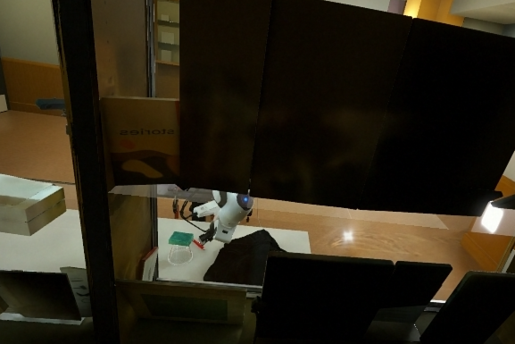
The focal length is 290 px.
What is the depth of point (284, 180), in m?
0.622
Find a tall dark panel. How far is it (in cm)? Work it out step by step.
Pixel: (206, 78)
Opposite edges: (179, 76), (260, 86)
Size in pixels = sqrt((260 - 179)^2 + (86 - 76)^2) = 82 px
True size: about 14.3 cm
Distance from the camera = focal length * true size / size in pixels = 290 * 14.3 / 82 = 50.6 cm
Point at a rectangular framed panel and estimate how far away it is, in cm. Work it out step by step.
Pixel: (233, 298)
Opposite edges: (125, 298), (244, 307)
Size in pixels = sqrt((244 - 125)^2 + (307 - 298)^2) = 119 px
True size: about 29.1 cm
Distance from the camera = focal length * true size / size in pixels = 290 * 29.1 / 119 = 70.9 cm
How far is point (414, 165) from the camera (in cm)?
62.9
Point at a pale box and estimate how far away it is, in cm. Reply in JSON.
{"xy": [19, 216], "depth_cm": 54.2}
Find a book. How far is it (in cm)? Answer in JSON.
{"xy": [146, 125], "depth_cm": 55.4}
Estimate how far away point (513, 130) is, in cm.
62.4
